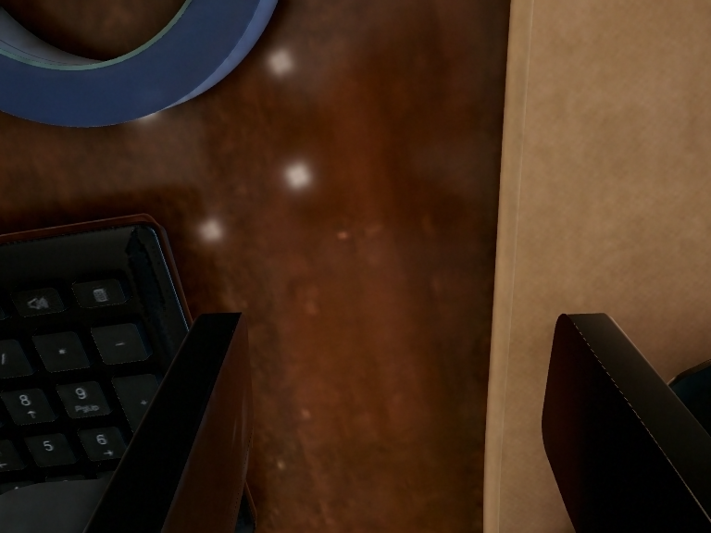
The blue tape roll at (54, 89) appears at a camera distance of 150 mm.
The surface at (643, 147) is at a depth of 174 mm.
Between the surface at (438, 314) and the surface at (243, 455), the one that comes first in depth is the surface at (243, 455).
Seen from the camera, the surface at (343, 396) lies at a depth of 216 mm.
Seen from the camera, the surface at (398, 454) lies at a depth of 225 mm.
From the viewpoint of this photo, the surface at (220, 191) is 188 mm away.
